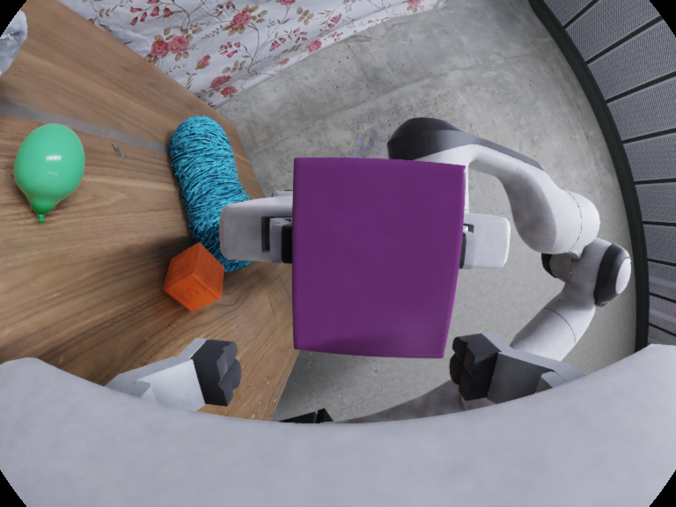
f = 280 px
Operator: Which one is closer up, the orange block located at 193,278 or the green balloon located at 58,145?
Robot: The green balloon
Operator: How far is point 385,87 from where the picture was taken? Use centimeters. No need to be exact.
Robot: 84 centimeters
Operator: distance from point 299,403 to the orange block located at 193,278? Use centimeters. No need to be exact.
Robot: 93 centimeters
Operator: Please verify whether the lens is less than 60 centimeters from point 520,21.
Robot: No
